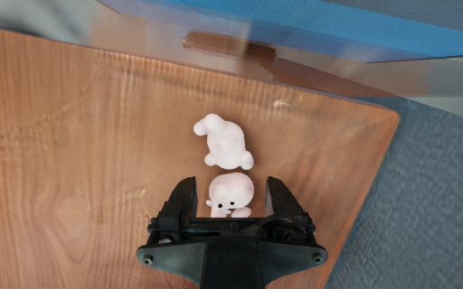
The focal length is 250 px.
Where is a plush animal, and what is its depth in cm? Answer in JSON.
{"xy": [222, 142], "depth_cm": 19.2}
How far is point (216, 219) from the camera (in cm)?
15.7
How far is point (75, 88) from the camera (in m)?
0.202
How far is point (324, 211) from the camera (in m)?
0.251
